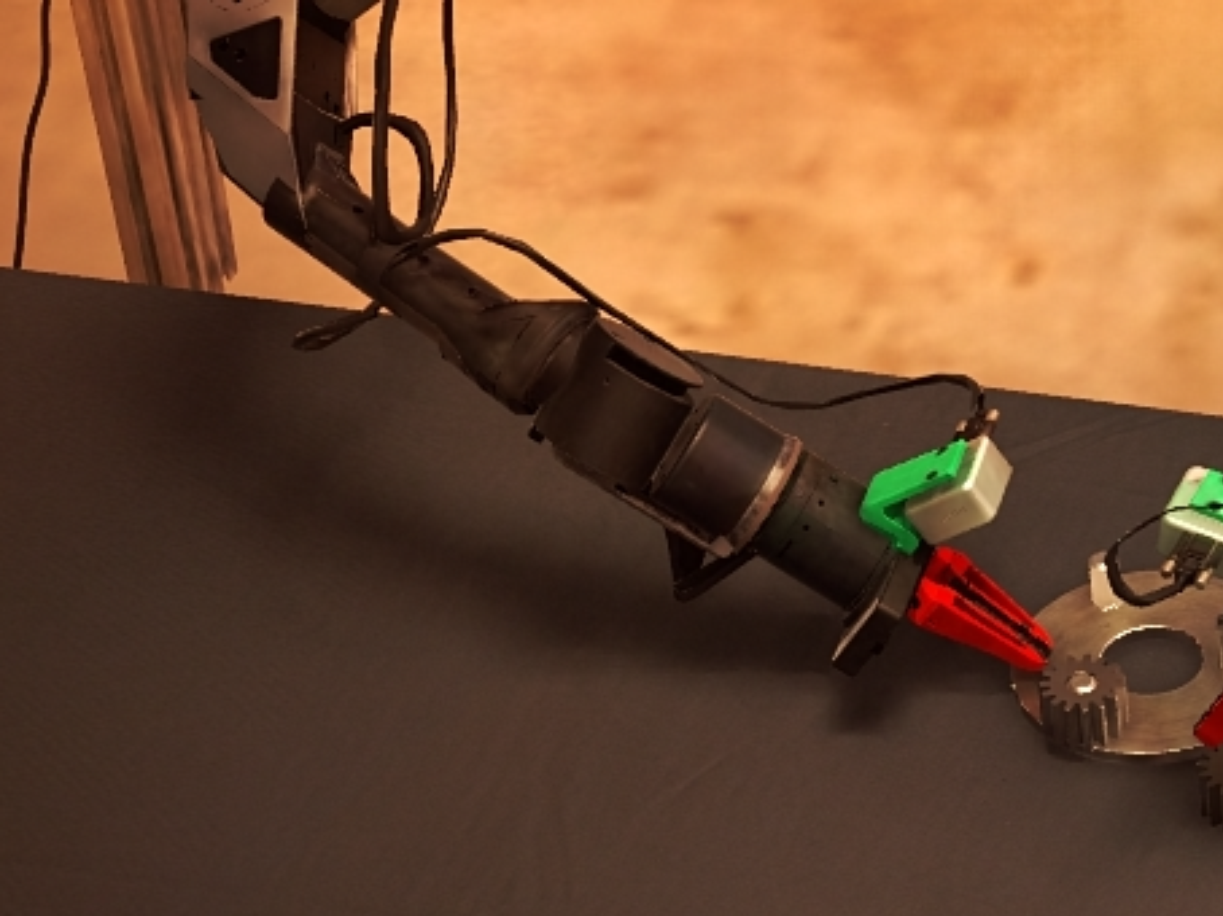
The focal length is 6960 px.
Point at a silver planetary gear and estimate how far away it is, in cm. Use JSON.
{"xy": [1108, 712], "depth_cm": 333.1}
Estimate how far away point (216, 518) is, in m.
3.54
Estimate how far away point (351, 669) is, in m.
3.44
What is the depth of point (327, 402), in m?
3.60
